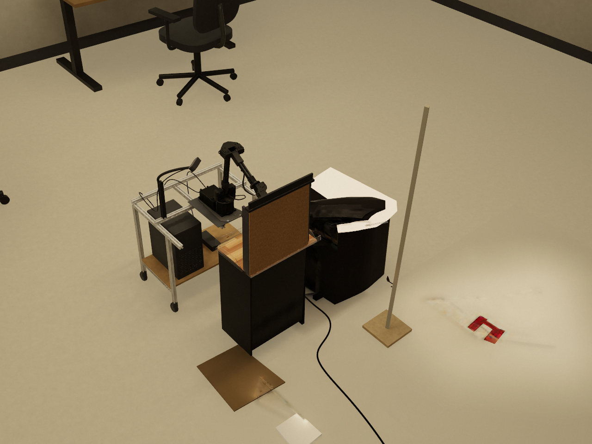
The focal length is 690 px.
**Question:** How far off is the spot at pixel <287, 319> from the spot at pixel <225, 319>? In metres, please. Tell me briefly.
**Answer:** Around 0.31 m, point to point.

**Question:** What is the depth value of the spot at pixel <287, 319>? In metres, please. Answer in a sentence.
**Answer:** That's 3.39 m.

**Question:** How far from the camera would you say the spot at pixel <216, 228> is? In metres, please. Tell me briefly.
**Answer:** 3.81 m from the camera.

